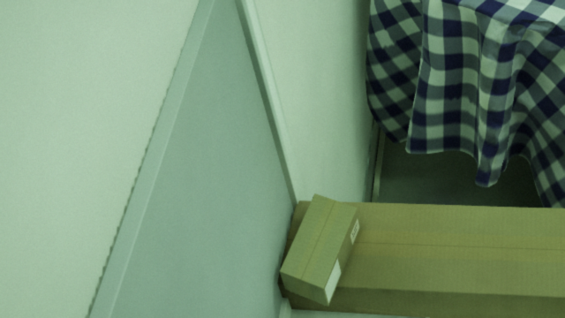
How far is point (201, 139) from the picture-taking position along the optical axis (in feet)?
3.161

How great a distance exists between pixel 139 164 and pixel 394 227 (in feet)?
1.922

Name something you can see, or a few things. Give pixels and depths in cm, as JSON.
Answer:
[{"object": "small carton", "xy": [330, 224], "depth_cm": 129.8}]

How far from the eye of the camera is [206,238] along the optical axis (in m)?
0.977

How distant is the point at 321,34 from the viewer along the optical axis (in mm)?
1737

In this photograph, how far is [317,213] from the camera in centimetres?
131.7

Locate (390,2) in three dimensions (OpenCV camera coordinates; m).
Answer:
(0.259, -0.375, 2.040)

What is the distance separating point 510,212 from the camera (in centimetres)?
131.6

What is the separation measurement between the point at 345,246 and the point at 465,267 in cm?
18.0

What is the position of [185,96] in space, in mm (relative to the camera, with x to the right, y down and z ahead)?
(-104, -67, 913)

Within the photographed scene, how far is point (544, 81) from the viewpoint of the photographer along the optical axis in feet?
5.907

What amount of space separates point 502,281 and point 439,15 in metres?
0.773

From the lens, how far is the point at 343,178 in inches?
78.80

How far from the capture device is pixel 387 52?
2.163 meters

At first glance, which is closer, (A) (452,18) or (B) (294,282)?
(B) (294,282)

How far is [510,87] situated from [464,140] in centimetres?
26.1

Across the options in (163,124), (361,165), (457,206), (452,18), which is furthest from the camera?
(361,165)

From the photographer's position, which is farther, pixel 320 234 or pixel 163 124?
pixel 320 234
